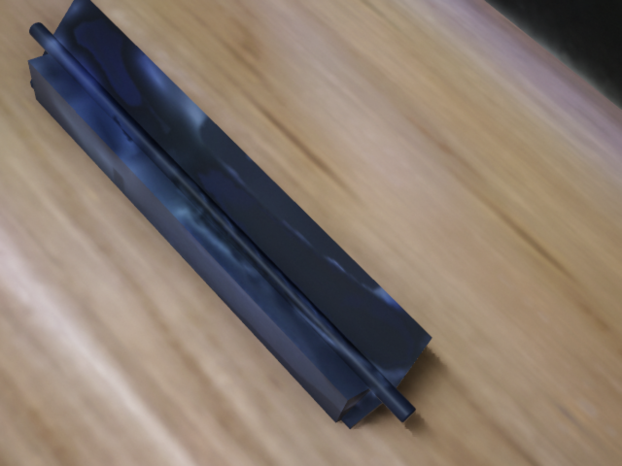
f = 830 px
camera range to the spot at [544, 218]: 9 inches
the spot at [298, 314] → the spot at [421, 346] length: 1 inch
estimated depth of the small dark bar @ [371, 356]: 7 inches
camera depth of the spot at [421, 346]: 7 inches
farther one between the spot at [414, 201] and the spot at [146, 414]: the spot at [414, 201]
lens-to-spot at [298, 314] distance: 7 inches
distance from camera to the spot at [406, 183]: 9 inches
